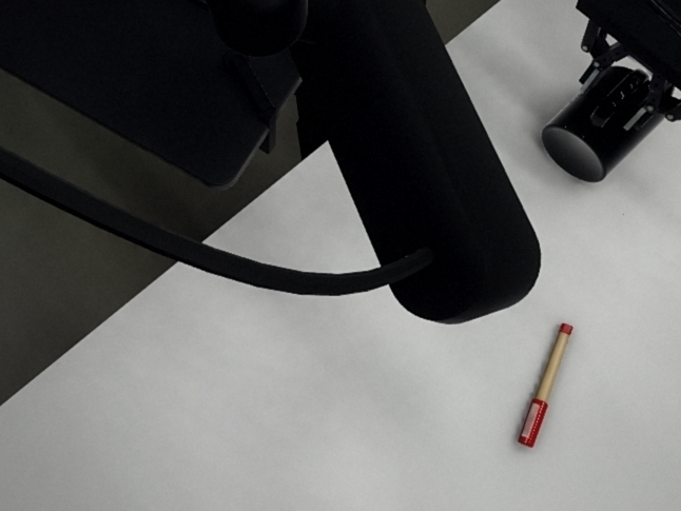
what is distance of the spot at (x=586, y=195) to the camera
roughly 32.1 inches
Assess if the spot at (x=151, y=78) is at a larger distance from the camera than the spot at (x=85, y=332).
no
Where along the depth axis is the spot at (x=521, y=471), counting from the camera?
roughly 29.4 inches
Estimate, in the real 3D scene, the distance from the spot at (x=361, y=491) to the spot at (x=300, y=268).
roughly 9.4 inches
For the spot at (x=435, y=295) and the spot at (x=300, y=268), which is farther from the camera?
the spot at (x=300, y=268)
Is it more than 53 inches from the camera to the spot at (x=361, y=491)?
no
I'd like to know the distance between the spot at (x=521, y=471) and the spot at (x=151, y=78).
roughly 21.5 inches
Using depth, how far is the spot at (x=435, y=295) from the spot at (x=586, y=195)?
roughly 27.3 inches
